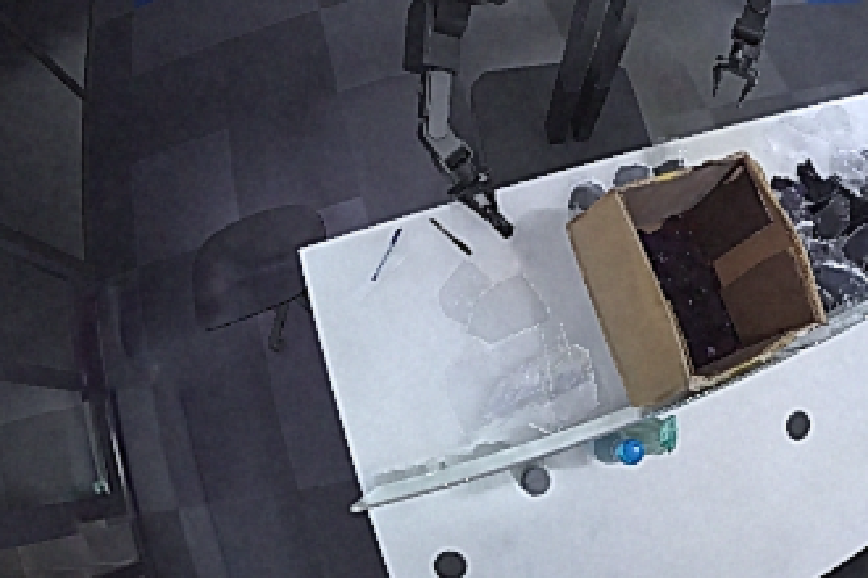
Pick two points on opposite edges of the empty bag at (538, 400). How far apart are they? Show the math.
True span: about 22.9 cm
Endpoints: (494, 427), (591, 369)
Span in the image = sqrt((591 - 494)^2 + (427 - 369)^2) = 113 px
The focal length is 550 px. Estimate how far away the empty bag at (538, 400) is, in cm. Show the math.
Distance from the camera = focal length * true span / span in the image = 550 * 22.9 / 113 = 111.5 cm
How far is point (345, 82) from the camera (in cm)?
224.7
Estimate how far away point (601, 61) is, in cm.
142.8
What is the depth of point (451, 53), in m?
1.123
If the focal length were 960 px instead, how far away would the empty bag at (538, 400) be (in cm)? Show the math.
Distance from the camera = focal length * true span / span in the image = 960 * 22.9 / 113 = 194.5 cm
